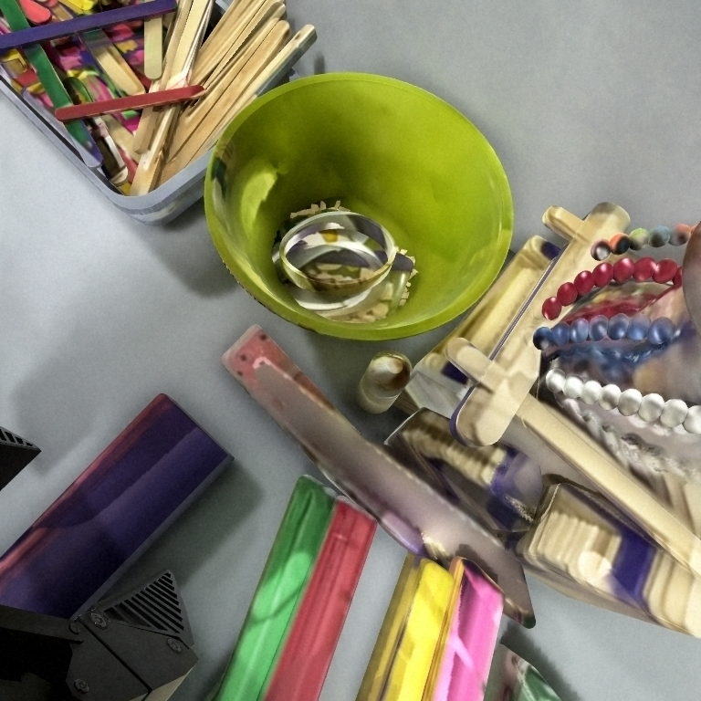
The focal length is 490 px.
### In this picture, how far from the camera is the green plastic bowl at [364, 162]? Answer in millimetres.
roughly 261mm

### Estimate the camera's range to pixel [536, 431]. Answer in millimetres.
roughly 158mm

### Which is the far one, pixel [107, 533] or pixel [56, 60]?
pixel [56, 60]

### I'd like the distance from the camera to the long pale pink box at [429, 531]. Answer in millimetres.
roughly 208mm

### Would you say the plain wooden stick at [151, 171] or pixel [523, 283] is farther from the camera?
the plain wooden stick at [151, 171]

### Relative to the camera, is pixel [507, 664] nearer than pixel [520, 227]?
yes

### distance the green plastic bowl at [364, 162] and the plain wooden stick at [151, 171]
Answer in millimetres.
roughly 108mm

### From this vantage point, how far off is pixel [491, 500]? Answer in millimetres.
roughly 192mm

